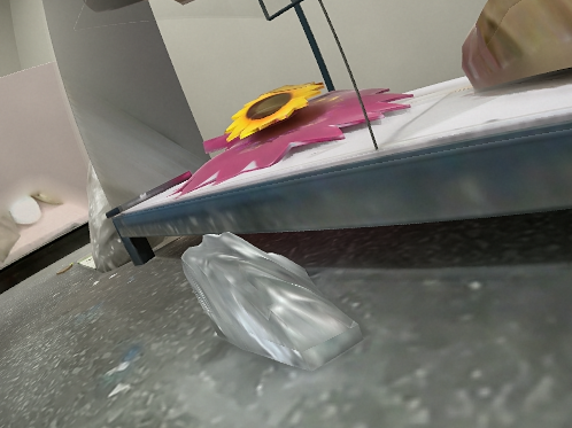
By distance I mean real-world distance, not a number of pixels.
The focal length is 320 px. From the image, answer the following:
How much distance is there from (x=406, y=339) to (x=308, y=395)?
5.1 cm

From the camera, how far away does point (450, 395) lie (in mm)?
94

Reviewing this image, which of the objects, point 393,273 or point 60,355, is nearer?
point 393,273

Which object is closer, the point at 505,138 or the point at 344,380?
the point at 505,138

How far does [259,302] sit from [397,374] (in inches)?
2.76

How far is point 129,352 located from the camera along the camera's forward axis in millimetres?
206

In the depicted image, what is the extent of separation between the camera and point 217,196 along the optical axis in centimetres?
22.3

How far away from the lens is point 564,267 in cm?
11.6

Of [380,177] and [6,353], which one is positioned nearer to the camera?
[380,177]

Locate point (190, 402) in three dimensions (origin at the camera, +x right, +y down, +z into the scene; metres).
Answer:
(-0.049, 0.099, 0.140)

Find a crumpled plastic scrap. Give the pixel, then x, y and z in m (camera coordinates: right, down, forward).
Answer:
(300, 324), at (0.007, 0.049, 0.136)

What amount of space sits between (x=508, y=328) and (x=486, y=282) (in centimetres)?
3.7

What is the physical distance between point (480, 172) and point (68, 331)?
398 mm

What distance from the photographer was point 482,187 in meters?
0.110

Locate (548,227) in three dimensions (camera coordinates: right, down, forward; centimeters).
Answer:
(16.4, 1.0, 15.0)

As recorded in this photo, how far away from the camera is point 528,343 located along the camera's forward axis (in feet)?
0.308

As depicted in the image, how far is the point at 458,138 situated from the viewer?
0.377 feet

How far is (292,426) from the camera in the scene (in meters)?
0.109
